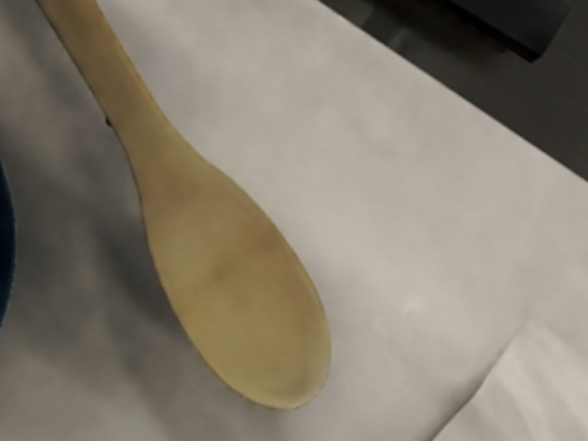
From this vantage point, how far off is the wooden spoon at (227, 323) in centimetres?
46.1
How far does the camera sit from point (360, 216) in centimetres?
53.0
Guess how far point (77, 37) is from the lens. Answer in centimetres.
46.0
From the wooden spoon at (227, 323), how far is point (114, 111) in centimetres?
9.7
